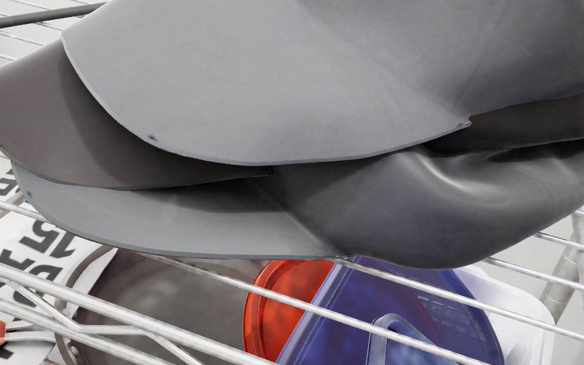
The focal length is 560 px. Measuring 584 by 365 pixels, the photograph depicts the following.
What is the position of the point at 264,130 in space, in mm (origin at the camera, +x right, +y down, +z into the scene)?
(-9, -17, 180)

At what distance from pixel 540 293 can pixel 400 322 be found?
0.665 m

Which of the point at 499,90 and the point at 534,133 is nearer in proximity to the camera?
the point at 499,90

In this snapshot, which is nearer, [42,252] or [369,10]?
[369,10]

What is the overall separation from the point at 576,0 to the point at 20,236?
1.918 feet

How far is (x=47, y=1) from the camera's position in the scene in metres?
0.851

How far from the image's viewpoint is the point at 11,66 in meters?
0.235

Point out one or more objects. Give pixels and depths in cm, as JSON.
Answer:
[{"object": "clothes hanger", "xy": [29, 17], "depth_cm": 39.2}]

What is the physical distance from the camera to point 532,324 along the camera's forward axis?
0.208 metres

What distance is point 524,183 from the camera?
0.221m

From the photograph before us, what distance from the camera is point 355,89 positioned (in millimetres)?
189

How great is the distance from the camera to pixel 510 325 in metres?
0.523

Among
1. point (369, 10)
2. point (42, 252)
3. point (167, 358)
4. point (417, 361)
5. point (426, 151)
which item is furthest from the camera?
point (42, 252)

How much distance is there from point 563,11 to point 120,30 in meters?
0.153

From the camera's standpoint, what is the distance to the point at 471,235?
0.673 ft

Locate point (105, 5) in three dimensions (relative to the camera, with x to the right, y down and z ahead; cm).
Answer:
(-7.2, -6.8, 21.6)

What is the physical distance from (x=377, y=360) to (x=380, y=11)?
0.266 meters

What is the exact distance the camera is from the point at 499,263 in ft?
0.772
